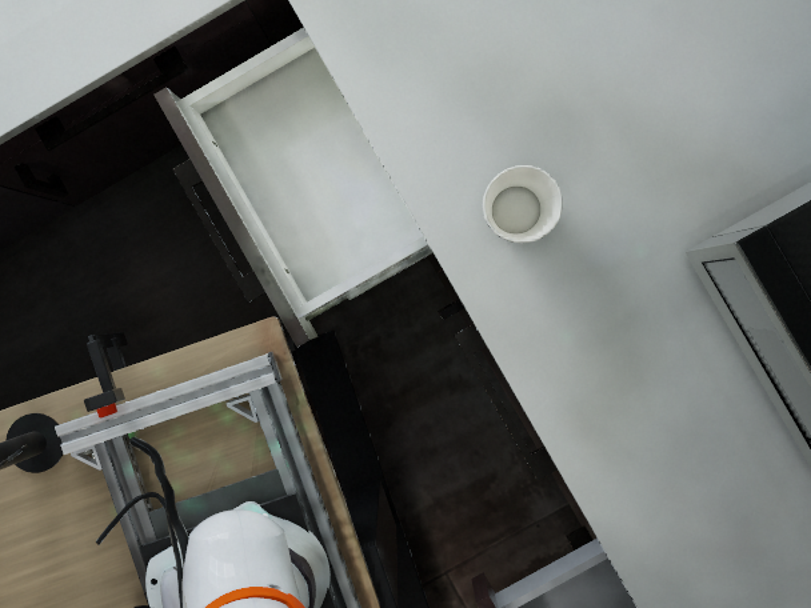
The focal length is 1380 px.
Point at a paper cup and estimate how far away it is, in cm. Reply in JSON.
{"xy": [511, 210], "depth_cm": 167.6}
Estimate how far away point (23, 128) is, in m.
1.772
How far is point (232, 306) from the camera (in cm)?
259.4
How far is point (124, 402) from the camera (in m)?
1.758
